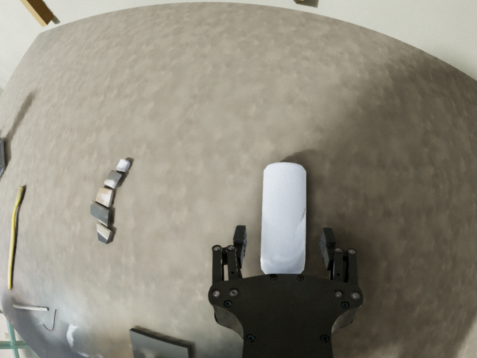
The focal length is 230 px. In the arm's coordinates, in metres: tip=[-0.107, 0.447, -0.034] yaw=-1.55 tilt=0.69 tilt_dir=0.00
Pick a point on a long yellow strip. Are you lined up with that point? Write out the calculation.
Long yellow strip: at (20, 189)
Spot straight below the gripper: (282, 237)
Offset right in the image ≈ -0.425 m
Offset up in the image ≈ 0.022 m
Image right, in the arm's axes = (cos(yaw), sin(yaw)) = (cos(-1.55), sin(-1.55)) = (0.021, -1.000)
Image up, in the arm's axes = (-sin(yaw), cos(yaw)) = (1.000, 0.021)
Move = offset right × image right + offset up × image up = -0.425 × (0.021, -1.000) + 0.022 × (1.000, 0.021) = (0.013, 0.425) m
Target = tip + move = (-0.107, 0.447) + (0.013, 0.425) = (-0.094, 0.872) m
Distance to move = √(0.013² + 0.425²) = 0.425 m
Lined up (within 0.02 m)? 0.425 ≥ 0.02, so no
